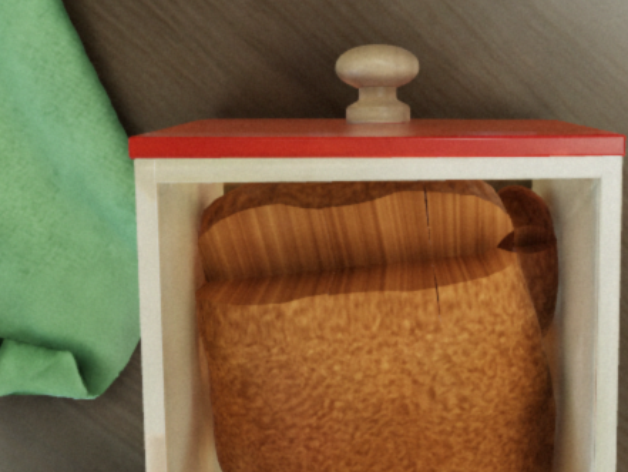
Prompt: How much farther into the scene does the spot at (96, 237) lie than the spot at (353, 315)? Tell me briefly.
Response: Something like 6.9 cm.

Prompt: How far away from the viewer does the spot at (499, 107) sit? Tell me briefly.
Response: 27.3 cm.

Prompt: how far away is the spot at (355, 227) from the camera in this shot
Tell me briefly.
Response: That's 23.8 cm.

